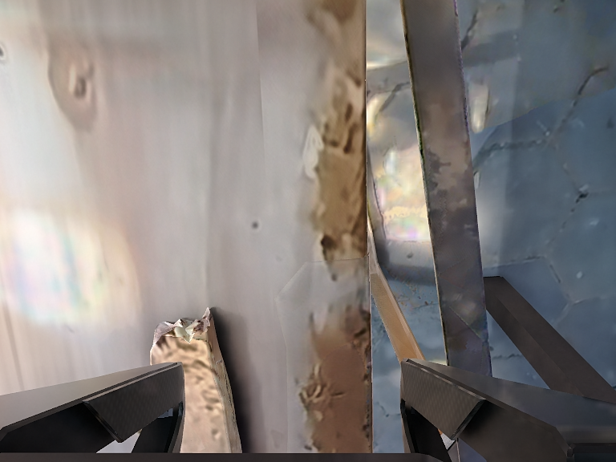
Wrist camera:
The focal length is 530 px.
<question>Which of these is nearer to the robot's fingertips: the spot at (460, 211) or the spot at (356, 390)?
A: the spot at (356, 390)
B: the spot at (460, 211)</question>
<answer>A</answer>
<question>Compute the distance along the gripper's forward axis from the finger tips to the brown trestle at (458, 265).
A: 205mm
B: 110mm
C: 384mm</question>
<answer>A</answer>
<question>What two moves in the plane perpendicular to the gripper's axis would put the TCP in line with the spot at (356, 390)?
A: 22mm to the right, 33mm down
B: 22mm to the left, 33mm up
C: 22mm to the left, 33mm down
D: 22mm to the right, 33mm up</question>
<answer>A</answer>
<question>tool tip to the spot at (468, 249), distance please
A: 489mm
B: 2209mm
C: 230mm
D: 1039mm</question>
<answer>C</answer>
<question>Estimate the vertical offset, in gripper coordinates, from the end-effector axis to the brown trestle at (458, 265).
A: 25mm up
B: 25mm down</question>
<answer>B</answer>
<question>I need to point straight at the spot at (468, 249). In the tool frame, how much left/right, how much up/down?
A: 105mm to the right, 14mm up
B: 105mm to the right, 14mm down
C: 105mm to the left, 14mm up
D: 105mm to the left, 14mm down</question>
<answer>B</answer>
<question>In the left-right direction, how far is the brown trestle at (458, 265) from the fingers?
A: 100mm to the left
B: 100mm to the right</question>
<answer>B</answer>
